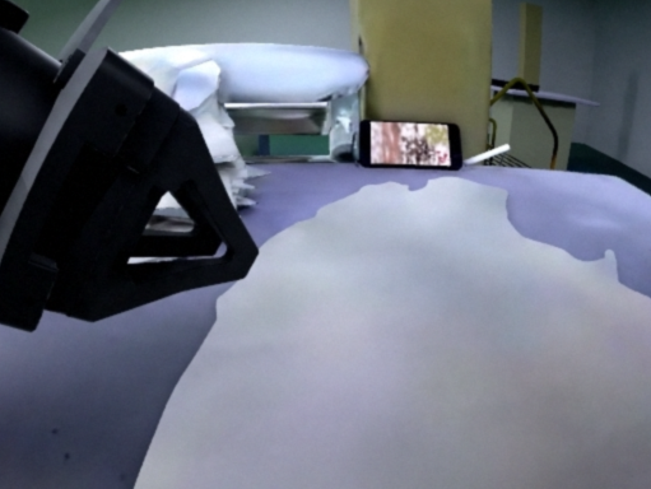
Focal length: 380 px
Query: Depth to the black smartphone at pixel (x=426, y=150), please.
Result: 56.7 centimeters
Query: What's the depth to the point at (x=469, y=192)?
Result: 47.2 centimeters
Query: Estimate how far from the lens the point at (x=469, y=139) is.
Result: 60.6 centimeters
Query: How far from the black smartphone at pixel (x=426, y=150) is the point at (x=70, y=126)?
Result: 56.3 centimeters
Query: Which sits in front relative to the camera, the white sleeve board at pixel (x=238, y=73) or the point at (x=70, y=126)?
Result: the point at (x=70, y=126)
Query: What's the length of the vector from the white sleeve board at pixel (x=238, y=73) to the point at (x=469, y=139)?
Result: 39.9 centimeters
